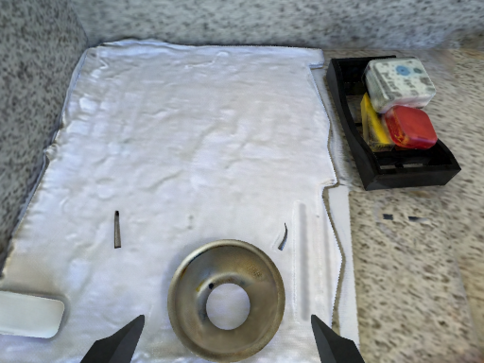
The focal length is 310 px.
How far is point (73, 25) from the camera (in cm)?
38.9
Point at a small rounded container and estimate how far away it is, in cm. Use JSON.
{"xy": [391, 81], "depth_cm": 33.2}
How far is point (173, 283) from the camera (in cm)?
22.1
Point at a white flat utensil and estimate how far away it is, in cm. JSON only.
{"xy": [12, 317], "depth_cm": 21.7}
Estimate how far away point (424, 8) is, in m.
0.396
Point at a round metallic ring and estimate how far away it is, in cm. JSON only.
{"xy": [256, 277], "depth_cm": 24.7}
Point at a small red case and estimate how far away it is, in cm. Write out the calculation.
Pixel: (416, 127)
Opposite edges: (385, 123), (434, 131)
Apparent size = √((434 − 385)² + (131 − 123)²) = 50 px
Physical size ≈ 5.0 cm
Depth = focal length × physical size ÷ apparent size = 310 × 5.0 ÷ 50 = 31.0 cm
